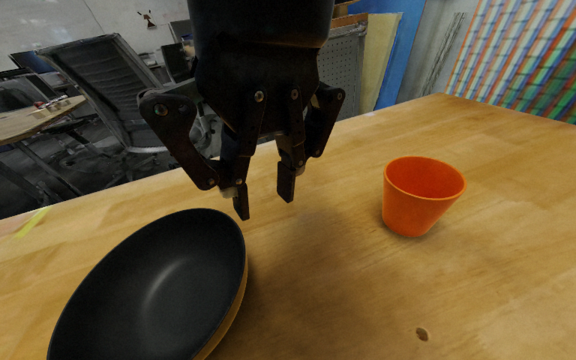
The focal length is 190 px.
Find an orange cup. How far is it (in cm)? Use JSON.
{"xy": [424, 190], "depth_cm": 25.1}
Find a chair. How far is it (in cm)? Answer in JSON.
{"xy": [104, 55], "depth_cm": 88.9}
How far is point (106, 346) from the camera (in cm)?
17.9
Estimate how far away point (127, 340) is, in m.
0.191
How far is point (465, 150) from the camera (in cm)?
35.9
